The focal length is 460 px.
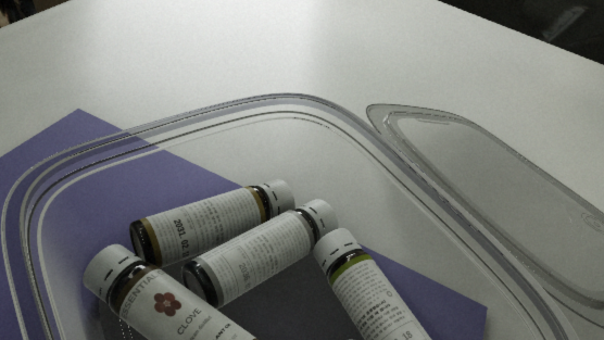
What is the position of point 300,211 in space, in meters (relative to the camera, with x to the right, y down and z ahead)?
(-0.001, 0.020, 0.226)

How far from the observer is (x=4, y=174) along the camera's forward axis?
234 millimetres

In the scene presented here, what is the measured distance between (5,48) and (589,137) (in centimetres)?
45.1

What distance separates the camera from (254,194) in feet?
0.74

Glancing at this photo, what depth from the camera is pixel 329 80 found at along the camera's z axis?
366mm

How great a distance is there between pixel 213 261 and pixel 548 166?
10.68 inches

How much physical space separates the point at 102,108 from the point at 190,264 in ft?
0.47

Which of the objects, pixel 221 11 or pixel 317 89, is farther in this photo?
pixel 221 11

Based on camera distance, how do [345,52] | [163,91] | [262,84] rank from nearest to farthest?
[163,91], [262,84], [345,52]

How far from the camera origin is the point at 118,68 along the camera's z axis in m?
0.32

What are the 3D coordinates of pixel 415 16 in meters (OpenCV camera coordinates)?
(0.121, -0.164, 0.495)

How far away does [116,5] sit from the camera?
1.245 feet

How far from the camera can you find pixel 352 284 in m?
0.20

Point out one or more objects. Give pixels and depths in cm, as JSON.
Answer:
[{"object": "white bottle", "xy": [252, 265], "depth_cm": 20.0}]

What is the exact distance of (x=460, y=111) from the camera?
0.38 m

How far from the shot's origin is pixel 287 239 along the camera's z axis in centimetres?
21.2

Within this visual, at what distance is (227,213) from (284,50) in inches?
8.20

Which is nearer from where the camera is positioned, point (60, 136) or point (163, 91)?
point (60, 136)
